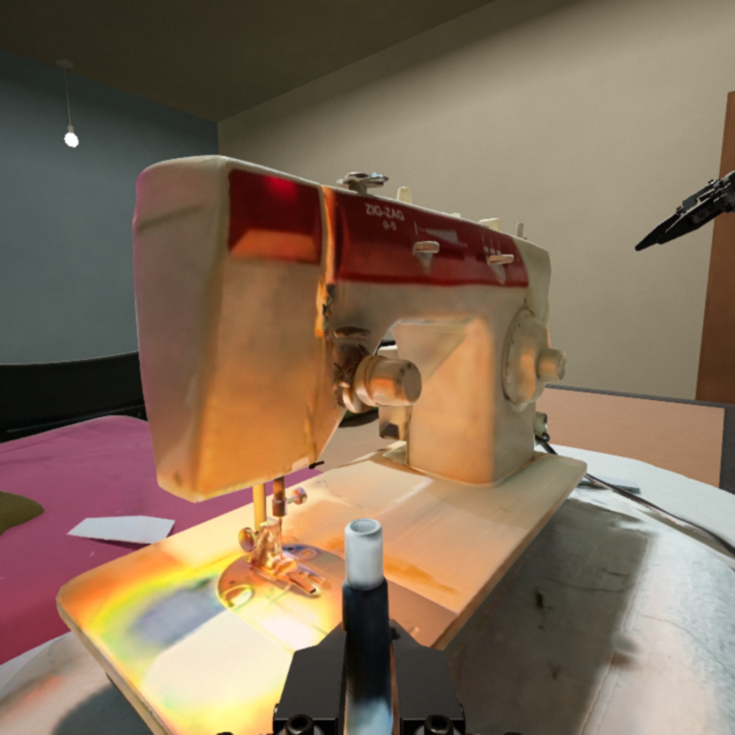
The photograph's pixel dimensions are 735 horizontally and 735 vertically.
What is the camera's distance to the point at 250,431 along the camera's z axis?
0.193 meters

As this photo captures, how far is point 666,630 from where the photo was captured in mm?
266

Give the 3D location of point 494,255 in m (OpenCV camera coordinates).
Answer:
(0.087, -0.077, 0.307)

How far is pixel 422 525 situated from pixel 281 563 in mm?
100

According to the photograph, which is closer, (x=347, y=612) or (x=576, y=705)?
(x=347, y=612)

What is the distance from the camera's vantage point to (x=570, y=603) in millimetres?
298

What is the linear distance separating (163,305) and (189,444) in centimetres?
5.9

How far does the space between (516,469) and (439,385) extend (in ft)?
0.362

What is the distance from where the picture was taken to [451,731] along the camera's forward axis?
0.079m

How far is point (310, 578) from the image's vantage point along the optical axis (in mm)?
234

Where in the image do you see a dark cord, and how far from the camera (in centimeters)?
(599, 483), 43.5 centimeters

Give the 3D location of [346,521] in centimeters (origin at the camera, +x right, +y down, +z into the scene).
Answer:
(-1.4, 10.4, 30.3)

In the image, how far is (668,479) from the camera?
0.552m

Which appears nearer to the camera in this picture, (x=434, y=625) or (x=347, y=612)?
(x=347, y=612)

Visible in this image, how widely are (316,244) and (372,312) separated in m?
0.054

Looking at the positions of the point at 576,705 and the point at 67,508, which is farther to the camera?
the point at 67,508

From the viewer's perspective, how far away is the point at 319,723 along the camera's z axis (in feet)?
0.286

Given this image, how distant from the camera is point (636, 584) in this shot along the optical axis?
31.2cm
